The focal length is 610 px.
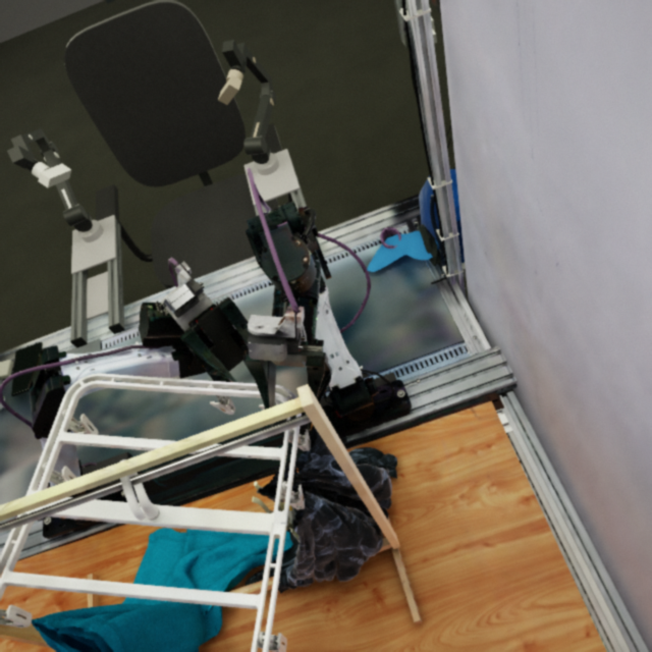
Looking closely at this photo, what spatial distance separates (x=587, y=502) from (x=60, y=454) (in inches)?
35.88

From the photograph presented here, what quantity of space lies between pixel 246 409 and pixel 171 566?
351 mm

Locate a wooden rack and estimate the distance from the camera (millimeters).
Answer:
(307,406), 613 millimeters

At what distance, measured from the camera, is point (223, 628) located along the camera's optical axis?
1.10 m

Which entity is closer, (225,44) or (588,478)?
(588,478)

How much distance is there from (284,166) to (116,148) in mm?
713

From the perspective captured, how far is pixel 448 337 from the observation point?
1316 millimetres

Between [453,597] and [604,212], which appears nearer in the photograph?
[604,212]

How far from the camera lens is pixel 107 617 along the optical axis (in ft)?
2.75

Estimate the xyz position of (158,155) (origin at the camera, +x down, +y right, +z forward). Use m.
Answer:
(-0.594, -0.584, 2.122)

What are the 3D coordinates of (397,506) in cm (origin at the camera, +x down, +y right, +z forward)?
(33.9, 13.5, 114.2)

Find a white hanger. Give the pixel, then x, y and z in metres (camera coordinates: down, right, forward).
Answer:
(240, 522), at (0.236, -0.102, 0.734)

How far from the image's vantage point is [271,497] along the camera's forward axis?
915 mm

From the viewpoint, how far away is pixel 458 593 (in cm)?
103.3

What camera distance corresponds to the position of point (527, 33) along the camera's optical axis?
62.0cm

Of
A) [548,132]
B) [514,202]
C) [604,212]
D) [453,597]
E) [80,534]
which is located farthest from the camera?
[80,534]

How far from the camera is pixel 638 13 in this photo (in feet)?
1.41

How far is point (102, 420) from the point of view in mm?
1436

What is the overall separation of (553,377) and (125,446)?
64.4cm
